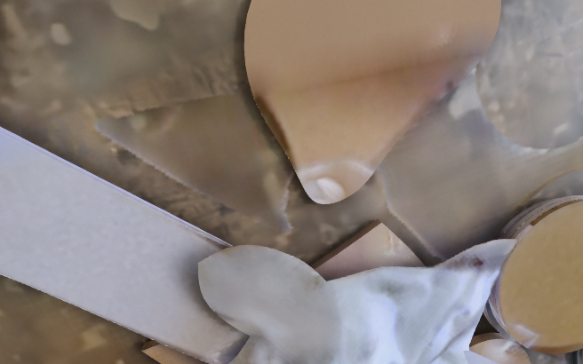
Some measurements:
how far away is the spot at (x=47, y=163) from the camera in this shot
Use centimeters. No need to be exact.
15 centimeters

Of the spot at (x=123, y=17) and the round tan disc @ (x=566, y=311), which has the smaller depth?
the spot at (x=123, y=17)

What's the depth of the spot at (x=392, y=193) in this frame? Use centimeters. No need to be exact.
19 centimeters

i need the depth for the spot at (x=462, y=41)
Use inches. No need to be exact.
7 inches

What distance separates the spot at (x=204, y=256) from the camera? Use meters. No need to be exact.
0.17 meters

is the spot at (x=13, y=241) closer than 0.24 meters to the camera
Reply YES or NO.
YES

